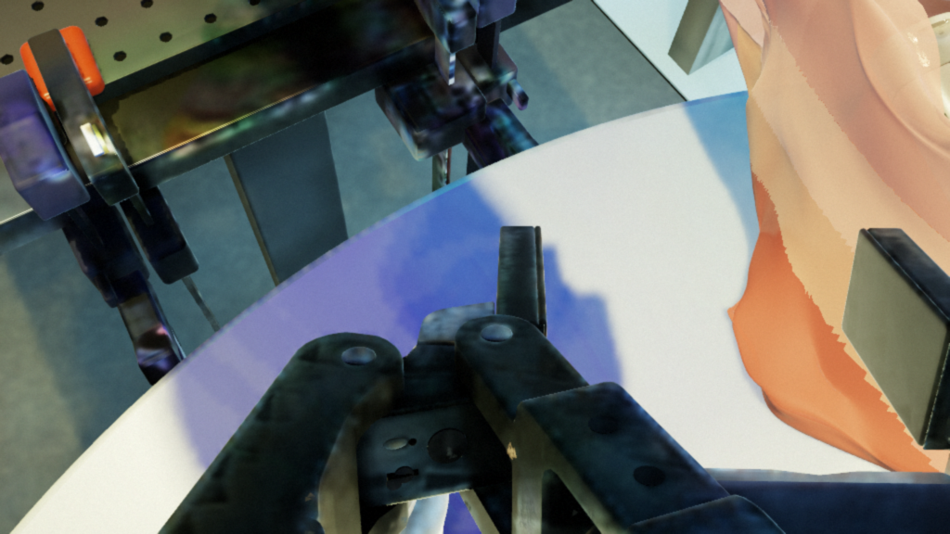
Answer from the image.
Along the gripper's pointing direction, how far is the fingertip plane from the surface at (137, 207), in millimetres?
~267 millimetres.

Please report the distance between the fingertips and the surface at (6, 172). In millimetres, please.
~401 millimetres.

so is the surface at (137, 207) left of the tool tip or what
Yes.

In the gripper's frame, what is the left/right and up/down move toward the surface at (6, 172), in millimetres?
286 millimetres left, 80 millimetres down.

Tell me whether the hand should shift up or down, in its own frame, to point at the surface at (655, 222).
Down.

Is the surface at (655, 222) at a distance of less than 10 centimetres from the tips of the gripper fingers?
No.

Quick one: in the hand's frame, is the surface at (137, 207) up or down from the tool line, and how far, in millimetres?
97 millimetres down.

